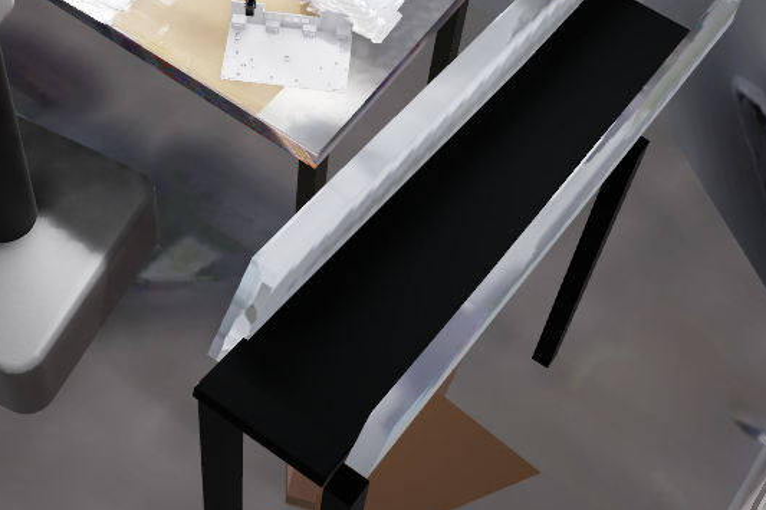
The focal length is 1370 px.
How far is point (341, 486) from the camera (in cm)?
162.5
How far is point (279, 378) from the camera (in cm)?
163.2
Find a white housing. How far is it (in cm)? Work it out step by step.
Pixel: (291, 39)
Opposite edges: (227, 39), (350, 53)
Size in the image = √((350 - 227)² + (53 - 39)²) = 124 px
Actual size ≈ 22.0 cm
Distance from the camera = focal length · actual size / size in the image = 1370 · 22.0 / 124 = 243.1 cm
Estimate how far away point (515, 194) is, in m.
1.940
